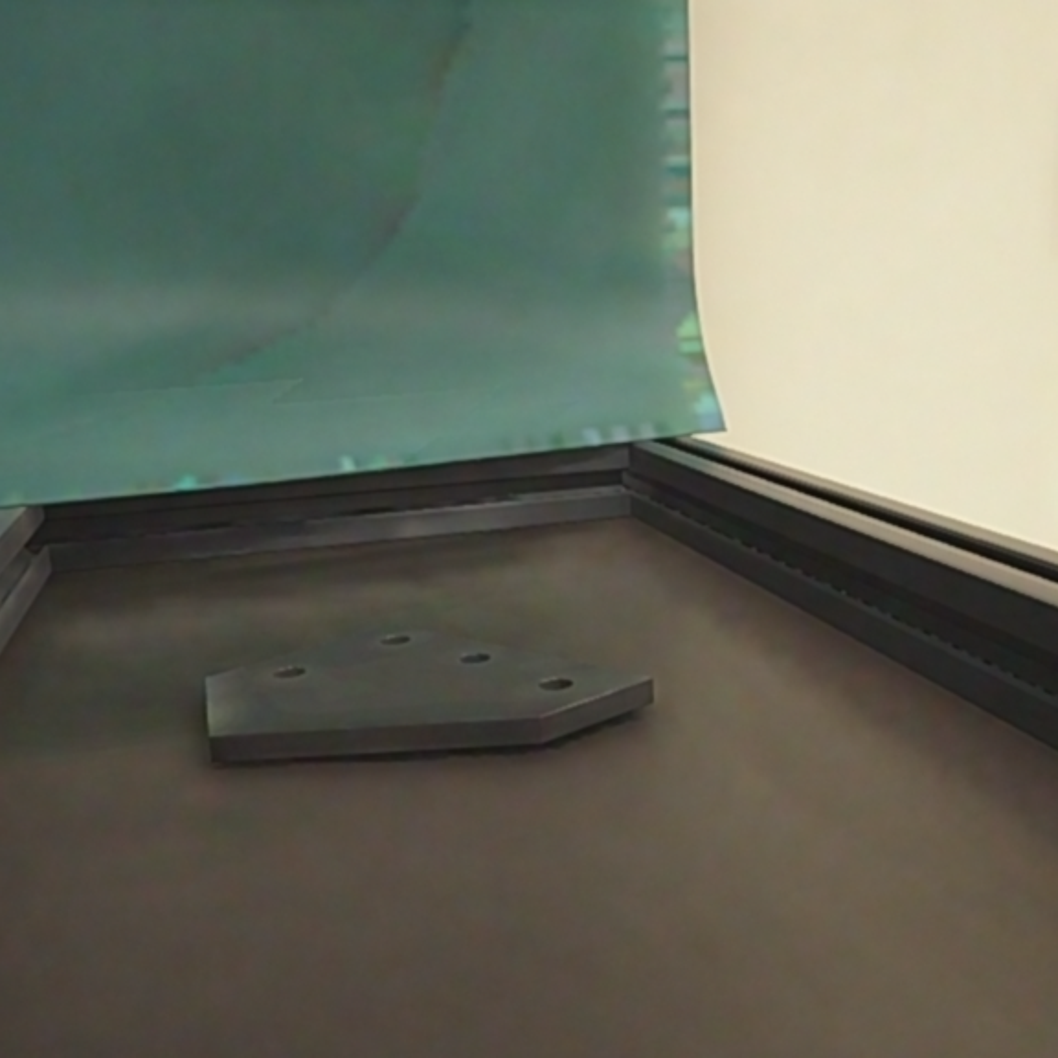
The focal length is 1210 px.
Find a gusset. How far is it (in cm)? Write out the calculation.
Location: (355, 713)
Endpoints: (207, 698), (631, 673)
Span in the image = √((631 - 207)² + (698 - 673)²) = 425 px
True span ≈ 6.4 cm
Depth = focal length · true span / span in the image = 1210 · 6.4 / 425 = 18.2 cm
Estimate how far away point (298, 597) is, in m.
0.26
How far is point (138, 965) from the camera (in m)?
0.12
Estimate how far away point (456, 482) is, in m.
0.31
